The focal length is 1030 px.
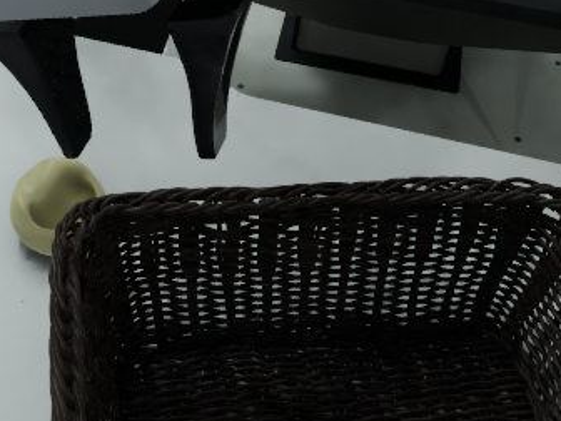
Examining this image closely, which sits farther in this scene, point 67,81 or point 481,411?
point 481,411

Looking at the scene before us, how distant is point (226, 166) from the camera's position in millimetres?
703

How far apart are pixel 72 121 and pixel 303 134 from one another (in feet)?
1.01

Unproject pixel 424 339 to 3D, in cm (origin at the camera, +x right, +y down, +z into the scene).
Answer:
(8.3, 7.5, 60.5)

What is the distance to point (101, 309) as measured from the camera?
0.54 m

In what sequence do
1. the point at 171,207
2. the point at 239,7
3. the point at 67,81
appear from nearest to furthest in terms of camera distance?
the point at 239,7 < the point at 67,81 < the point at 171,207

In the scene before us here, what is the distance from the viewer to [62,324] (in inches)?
18.58

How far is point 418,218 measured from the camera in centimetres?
57.3

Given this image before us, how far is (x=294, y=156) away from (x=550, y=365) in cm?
23.1

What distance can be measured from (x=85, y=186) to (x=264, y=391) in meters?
0.18

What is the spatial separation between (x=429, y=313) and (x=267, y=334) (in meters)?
0.10

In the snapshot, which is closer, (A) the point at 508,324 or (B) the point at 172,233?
(B) the point at 172,233

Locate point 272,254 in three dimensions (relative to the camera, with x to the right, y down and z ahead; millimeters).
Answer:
(-4, 24, 565)

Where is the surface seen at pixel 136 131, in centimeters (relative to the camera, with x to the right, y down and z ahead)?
(-10.1, -5.5, 71.5)

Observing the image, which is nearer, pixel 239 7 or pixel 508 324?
pixel 239 7

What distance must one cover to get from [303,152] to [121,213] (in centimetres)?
21.8

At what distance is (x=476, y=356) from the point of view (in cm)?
60.5

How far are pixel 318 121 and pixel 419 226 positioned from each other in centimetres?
19.3

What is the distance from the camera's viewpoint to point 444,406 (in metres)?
0.57

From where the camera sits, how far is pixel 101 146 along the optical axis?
0.70 meters

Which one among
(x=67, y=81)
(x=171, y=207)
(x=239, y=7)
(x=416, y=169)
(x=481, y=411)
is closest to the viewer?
(x=239, y=7)

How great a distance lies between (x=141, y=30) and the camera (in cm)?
182.9

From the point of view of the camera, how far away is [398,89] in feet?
3.45
